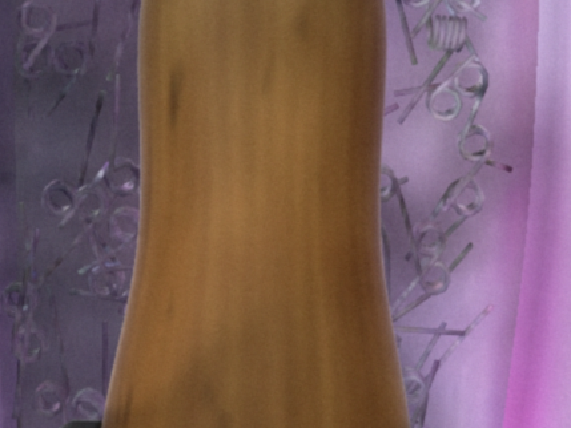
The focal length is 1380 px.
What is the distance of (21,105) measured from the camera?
15.5 centimetres

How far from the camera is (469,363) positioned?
0.528 ft

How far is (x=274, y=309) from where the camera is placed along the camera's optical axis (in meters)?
0.107

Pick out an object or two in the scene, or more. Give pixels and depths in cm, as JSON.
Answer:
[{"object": "spring", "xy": [48, 31], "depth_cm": 14.8}]

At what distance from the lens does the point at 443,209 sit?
0.501 ft

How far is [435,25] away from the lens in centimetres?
14.9

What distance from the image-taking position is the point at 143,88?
0.388 ft

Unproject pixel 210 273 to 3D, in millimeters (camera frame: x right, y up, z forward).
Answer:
(-6, -5, 109)

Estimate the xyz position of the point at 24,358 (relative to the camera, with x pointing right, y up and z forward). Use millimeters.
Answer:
(-30, -16, 157)

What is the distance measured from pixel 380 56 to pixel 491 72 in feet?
0.125

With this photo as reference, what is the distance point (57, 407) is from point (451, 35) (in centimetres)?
6.2

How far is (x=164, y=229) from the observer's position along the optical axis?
0.370ft

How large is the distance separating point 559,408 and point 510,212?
0.077 ft

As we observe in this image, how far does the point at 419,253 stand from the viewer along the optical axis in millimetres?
154
